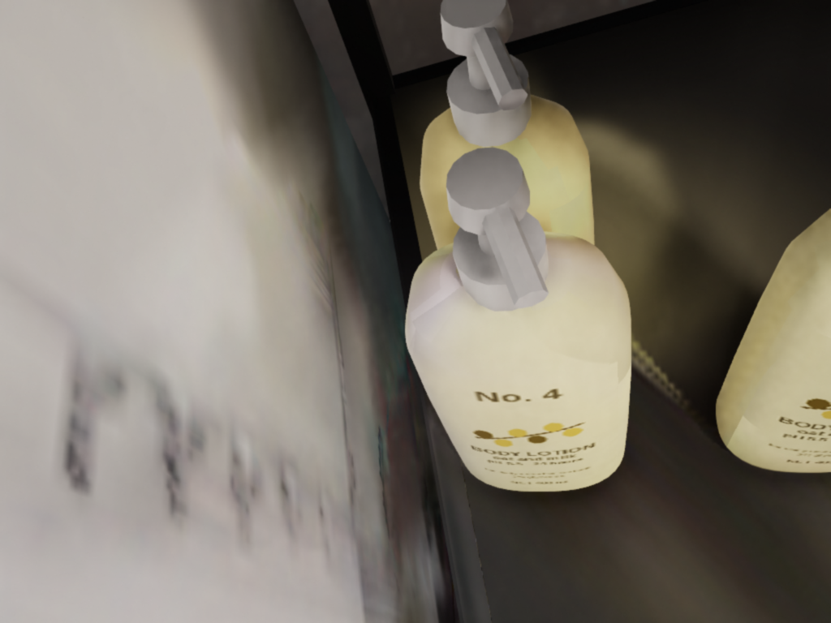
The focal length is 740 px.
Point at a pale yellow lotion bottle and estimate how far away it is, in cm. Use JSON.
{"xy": [547, 360], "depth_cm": 21.0}
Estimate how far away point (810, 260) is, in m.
0.205
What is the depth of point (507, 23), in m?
0.198
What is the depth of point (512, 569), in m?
0.327
